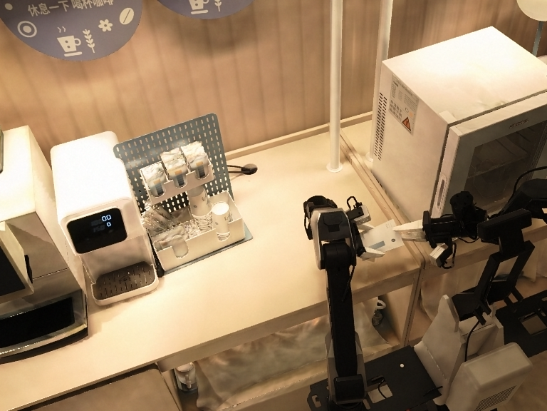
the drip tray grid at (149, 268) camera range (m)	1.6
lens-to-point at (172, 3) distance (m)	1.4
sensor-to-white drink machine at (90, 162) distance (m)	1.5
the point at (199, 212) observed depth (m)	1.7
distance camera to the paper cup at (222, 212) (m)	1.6
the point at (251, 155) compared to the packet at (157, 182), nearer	packet at (157, 182)
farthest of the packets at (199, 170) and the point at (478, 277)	point at (478, 277)
